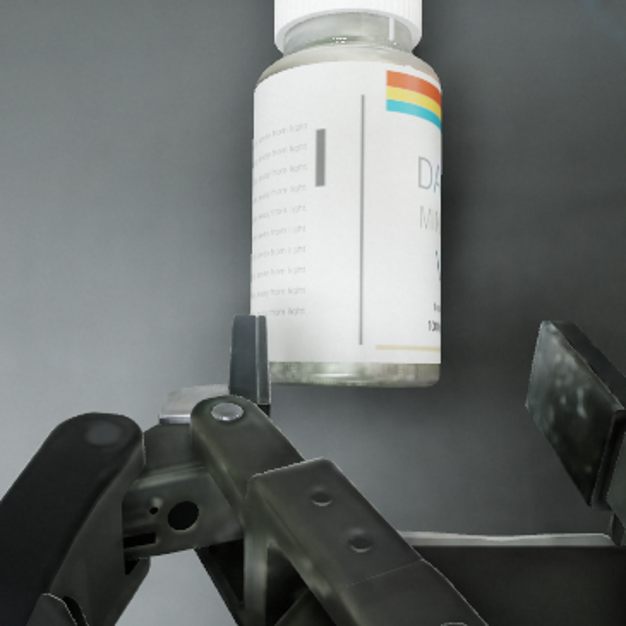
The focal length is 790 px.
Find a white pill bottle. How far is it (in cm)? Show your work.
Position in the image: (325, 206)
Edges: (345, 12), (345, 387)
Span in pixels = 387 - 12 = 375 px
True span: about 9.4 cm
Depth = focal length * true span / span in pixels = 790 * 9.4 / 375 = 19.8 cm
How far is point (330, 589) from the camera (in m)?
0.085
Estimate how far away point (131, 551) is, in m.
0.120
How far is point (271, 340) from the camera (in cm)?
19.5
